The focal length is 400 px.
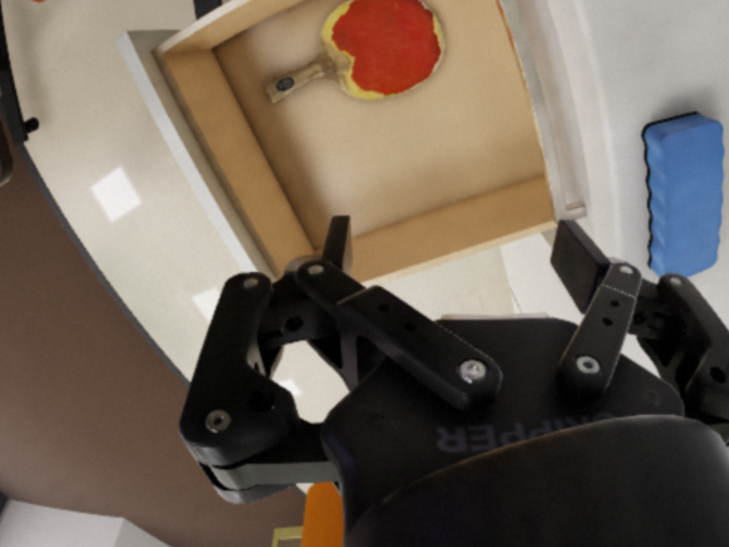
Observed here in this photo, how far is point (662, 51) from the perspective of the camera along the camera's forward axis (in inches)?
6.07

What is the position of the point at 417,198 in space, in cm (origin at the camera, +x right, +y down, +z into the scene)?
(8.2, -11.7, 61.1)

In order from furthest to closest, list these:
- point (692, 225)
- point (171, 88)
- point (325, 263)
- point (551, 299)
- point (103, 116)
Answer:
point (103, 116)
point (551, 299)
point (171, 88)
point (692, 225)
point (325, 263)

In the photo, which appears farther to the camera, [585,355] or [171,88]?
[171,88]

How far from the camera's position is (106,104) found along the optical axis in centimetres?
96.3

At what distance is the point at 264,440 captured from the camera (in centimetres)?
7.1

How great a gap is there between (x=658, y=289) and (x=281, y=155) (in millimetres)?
554

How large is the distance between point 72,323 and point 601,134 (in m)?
1.935

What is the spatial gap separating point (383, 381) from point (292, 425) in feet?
0.069

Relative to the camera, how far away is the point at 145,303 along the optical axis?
53.70 inches

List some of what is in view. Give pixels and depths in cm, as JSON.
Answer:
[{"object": "red ping pong paddle", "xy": [372, 52], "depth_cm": 48.3}, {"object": "blue sponge", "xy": [685, 150], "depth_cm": 16.4}]

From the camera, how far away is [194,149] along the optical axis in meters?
0.415

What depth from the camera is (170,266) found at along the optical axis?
127.0cm

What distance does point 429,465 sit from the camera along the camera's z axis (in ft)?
0.208

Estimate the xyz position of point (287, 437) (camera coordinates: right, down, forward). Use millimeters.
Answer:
(-15, 33, 74)

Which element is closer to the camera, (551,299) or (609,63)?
(609,63)

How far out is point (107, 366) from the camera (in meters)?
1.577

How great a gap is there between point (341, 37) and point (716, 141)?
0.459 m
